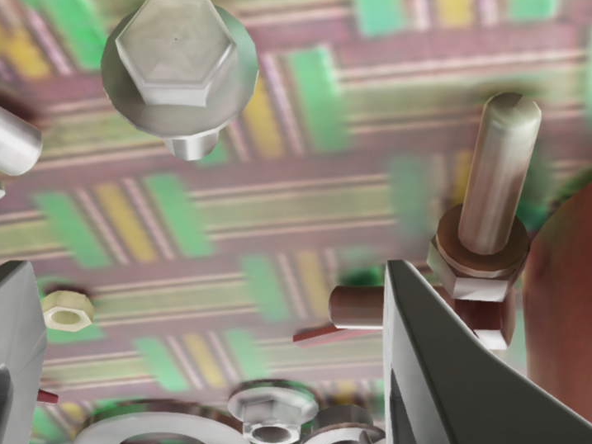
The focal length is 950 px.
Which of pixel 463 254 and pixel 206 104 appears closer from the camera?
pixel 206 104

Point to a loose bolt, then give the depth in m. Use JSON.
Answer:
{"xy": [466, 235], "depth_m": 0.190}

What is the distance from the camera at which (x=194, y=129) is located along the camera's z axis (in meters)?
0.148

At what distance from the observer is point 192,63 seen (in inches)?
5.62

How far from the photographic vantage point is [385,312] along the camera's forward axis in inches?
4.97

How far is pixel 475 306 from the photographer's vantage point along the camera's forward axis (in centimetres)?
20.7

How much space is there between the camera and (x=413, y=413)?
9.5cm

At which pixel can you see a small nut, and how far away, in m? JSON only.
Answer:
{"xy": [79, 314], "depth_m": 0.233}

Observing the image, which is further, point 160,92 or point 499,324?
point 499,324

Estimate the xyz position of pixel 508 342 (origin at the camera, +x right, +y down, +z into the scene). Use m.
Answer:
(0.047, 0.027, 0.210)

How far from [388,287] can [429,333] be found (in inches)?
0.89

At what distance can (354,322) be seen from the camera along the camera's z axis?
0.729 feet

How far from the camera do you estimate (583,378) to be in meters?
0.169

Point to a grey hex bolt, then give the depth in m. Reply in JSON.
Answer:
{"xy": [188, 43], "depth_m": 0.144}

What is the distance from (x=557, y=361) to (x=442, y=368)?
0.326 feet

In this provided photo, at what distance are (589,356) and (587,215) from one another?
0.029m

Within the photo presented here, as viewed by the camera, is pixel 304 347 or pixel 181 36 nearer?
pixel 181 36

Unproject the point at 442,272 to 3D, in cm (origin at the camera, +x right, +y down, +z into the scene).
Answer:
(3.1, 1.1, 19.7)

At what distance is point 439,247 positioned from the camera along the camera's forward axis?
0.194m

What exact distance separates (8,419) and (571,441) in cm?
7.2
